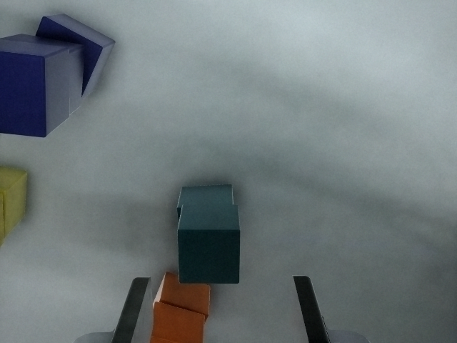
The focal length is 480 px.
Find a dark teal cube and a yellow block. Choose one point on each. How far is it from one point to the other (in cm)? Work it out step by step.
Dark teal cube: at (218, 245), depth ≈ 19.4 cm
Yellow block: at (15, 183), depth ≈ 22.3 cm
Gap in the image plane ≈ 9.8 cm
Depth gap = 22.3 - 19.4 = 2.9 cm
Total distance = √(gap in the image plane² + depth gap²) = √(9.8² + 2.9²) = 10.2 cm
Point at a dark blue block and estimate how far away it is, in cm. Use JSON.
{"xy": [101, 50], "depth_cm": 19.2}
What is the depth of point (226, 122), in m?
0.230
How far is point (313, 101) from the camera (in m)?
0.226
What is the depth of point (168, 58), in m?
0.219
